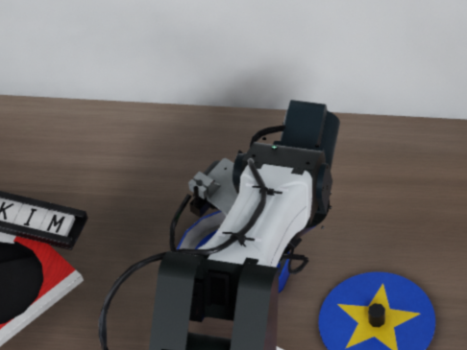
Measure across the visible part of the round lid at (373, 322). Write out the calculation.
Physical size ≈ 12.9 cm
Opposite edges: (319, 322), (435, 322)
Size in the image = 435 - 319 = 116 px
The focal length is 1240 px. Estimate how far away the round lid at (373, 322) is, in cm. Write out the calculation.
Distance = focal length × physical size / size in the image = 1240 × 12.9 / 116 = 137.9 cm
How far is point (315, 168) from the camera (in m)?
1.131
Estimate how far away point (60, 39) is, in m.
1.486
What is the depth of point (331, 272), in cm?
141.9
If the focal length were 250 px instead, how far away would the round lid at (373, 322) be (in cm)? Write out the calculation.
Distance = focal length × physical size / size in the image = 250 × 12.9 / 116 = 27.8 cm
